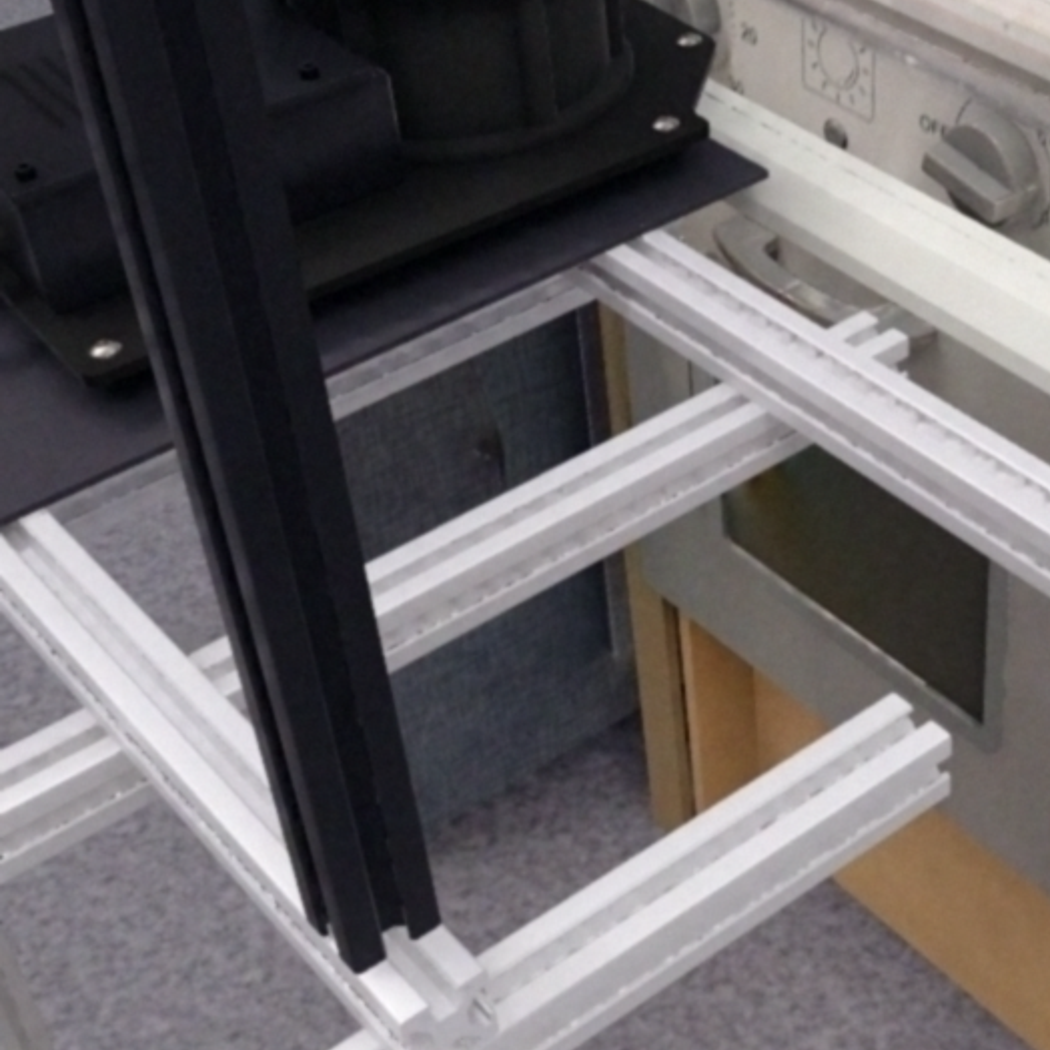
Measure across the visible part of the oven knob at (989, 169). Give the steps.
True span ~ 4.2 cm
Edges: (951, 126), (1027, 212)
Apparent span = sqrt((1027 - 951)**2 + (212 - 126)**2) = 115 px
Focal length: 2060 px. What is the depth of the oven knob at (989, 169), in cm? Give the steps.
Distance from the camera = focal length * true span / apparent span = 2060 * 4.2 / 115 = 75.2 cm
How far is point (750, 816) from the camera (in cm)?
45.6
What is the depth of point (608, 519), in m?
0.553
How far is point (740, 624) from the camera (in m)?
1.079
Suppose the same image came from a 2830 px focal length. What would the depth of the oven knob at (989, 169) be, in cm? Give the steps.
Distance from the camera = focal length * true span / apparent span = 2830 * 4.2 / 115 = 103.4 cm
